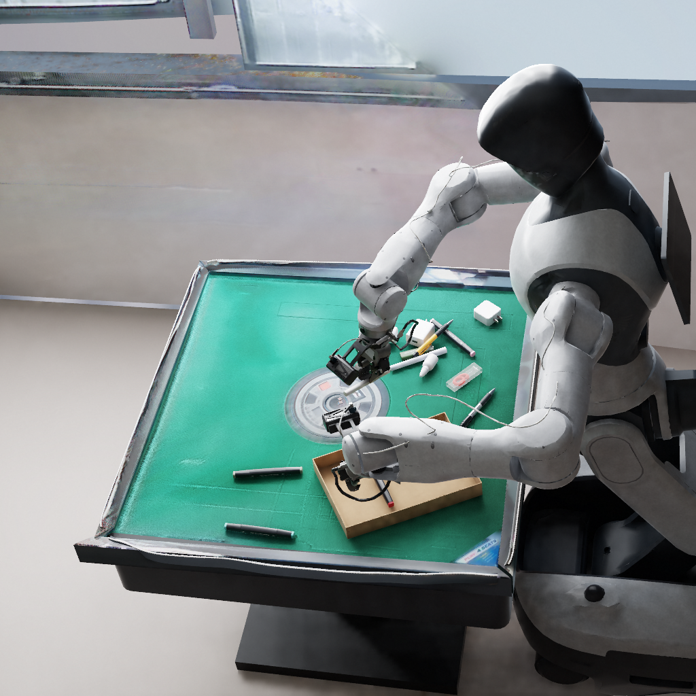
What's the z-distance of point (618, 457) from the camera in feet? Format: JSON
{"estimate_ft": 9.2}
I'd like the distance from the camera to the black marker at pixel (256, 474). Measure in feet. Format: JSON
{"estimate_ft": 9.5}
What's the camera depth reading for the small white charger at pixel (482, 313) in feet? Format: JSON
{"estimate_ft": 10.3}
Check whether the distance from the camera to point (502, 176) is below 20 ft. Format: JSON
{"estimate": true}
Say the depth of point (303, 446). Measure in feet. Format: JSON
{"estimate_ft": 9.7}
